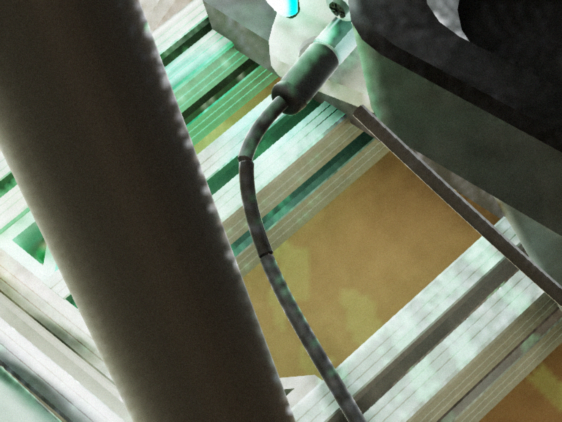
Prompt: how far away is the spot at [407, 290] from the camera in this shot
I need it in inches.
Response: approximately 28.8 inches

Prompt: how far away is the spot at [205, 61] from the camera in this shot
I need it in inches.
Response: approximately 31.2 inches

Prompt: how far away is the spot at [106, 207] from the camera in this shot
I need it in inches.
Response: approximately 13.5 inches

Prompt: how far away is the spot at [186, 82] from the camera in this shot
I need it in inches.
Response: approximately 31.0 inches

